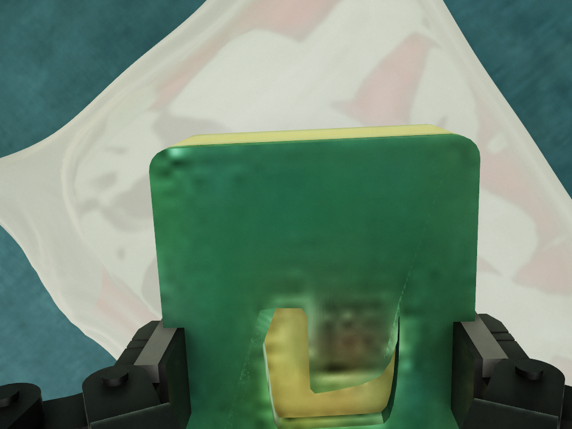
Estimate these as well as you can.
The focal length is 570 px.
Find how much deeper the point at (547, 147) is than the point at (568, 424) in this image. -> 12.1 cm
Identify whichever of the point at (441, 143) and the point at (48, 72) lies farther from the camera. -> The point at (48, 72)
How far is the point at (441, 143) away from the point at (48, 72)? -> 16.5 cm
What depth would a depth sensor at the camera report for the point at (315, 227)? -> 12.6 cm
Find the depth of the point at (167, 392). -> 11.7 cm
So how far is the point at (315, 227) from the point at (167, 392)? -> 4.6 cm
At what distance from the camera does the point at (260, 312) appear? -> 13.1 cm
